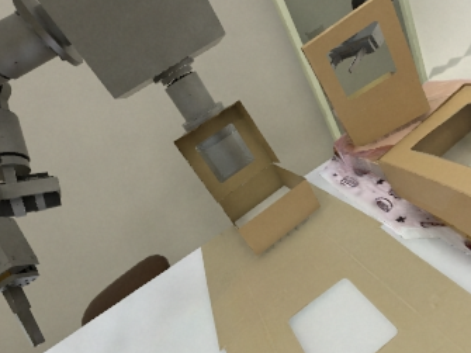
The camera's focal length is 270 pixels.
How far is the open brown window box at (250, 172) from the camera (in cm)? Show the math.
Actual span: about 16.8 cm
Opposite edges: (215, 199), (275, 154)
Span in pixels = sqrt((275 - 215)^2 + (199 - 154)^2) = 75 px
Depth = focal length * actual span / span in pixels = 270 * 16.8 / 75 = 60.5 cm
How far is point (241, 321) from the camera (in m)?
0.40
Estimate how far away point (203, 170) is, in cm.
59.5
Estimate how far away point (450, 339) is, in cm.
25.9
